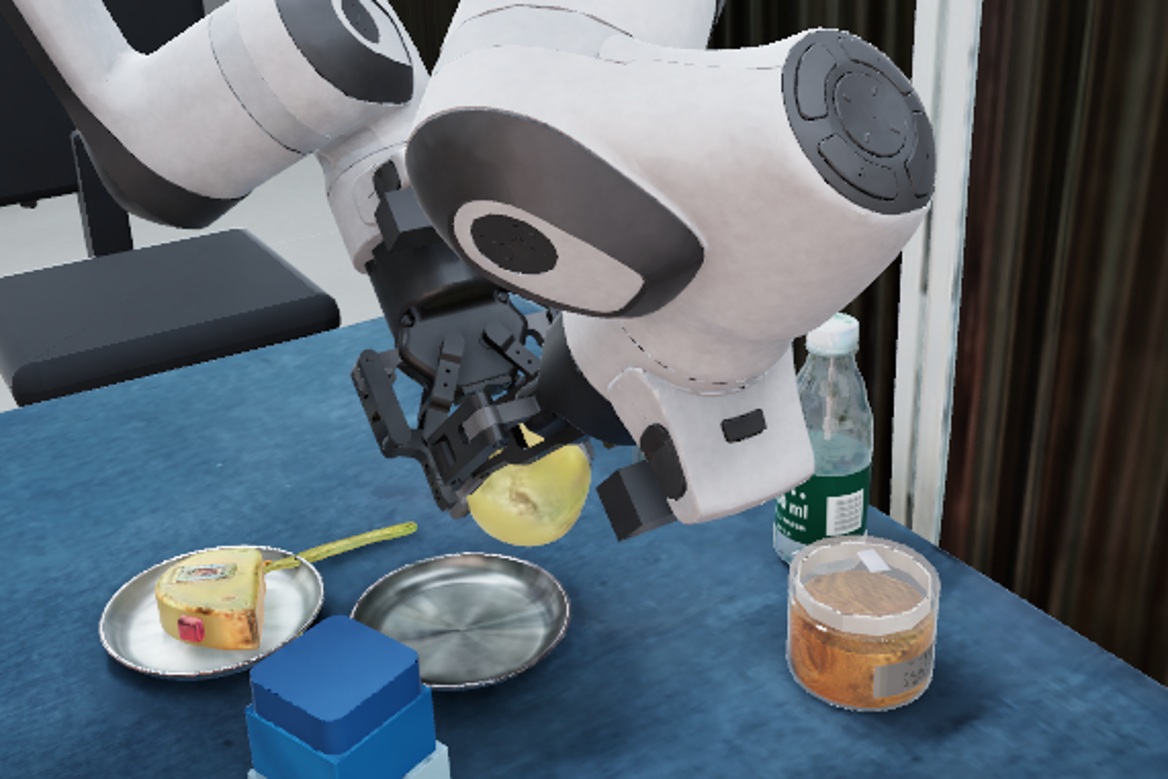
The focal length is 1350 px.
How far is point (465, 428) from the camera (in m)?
0.62
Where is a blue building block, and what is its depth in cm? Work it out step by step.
Pixel: (340, 694)
Opposite edges: (253, 697), (431, 697)
Span in the image = 431 - 253 = 178 px
Physical span ≈ 8.2 cm
Depth = focal length × physical span / span in the image = 1350 × 8.2 / 178 = 62.2 cm
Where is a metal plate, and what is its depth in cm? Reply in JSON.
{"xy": [461, 600], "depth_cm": 87.8}
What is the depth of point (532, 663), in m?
0.80
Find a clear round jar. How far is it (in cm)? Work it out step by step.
Pixel: (909, 663)
Opposite edges: (787, 652), (932, 666)
Span in the image = √((932 - 787)² + (666 - 652)²) = 146 px
Physical span ≈ 8.1 cm
Depth = focal length × physical span / span in the image = 1350 × 8.1 / 146 = 74.9 cm
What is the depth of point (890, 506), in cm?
106.1
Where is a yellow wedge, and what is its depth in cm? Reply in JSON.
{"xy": [197, 604], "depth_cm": 82.8}
